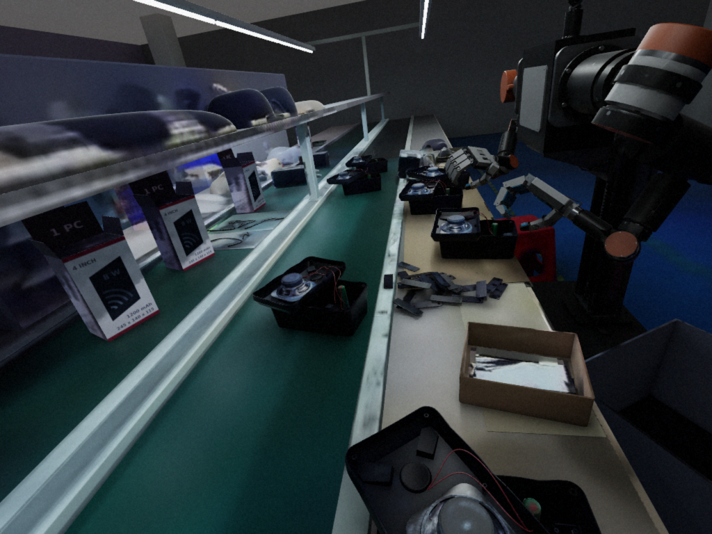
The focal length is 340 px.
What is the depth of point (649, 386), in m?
1.06
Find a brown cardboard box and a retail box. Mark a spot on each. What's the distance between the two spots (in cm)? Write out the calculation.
Brown cardboard box: at (555, 342), depth ≈ 69.5 cm
Retail box: at (250, 197), depth ≈ 198.7 cm
Difference in the image plane ≈ 116.1 cm
Depth difference = 198.7 − 69.5 = 129.2 cm
Straight-line distance = √(difference in the image plane² + depth difference²) = √(116.1² + 129.2²) = 173.7 cm
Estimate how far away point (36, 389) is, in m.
0.85
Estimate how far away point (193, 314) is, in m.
1.00
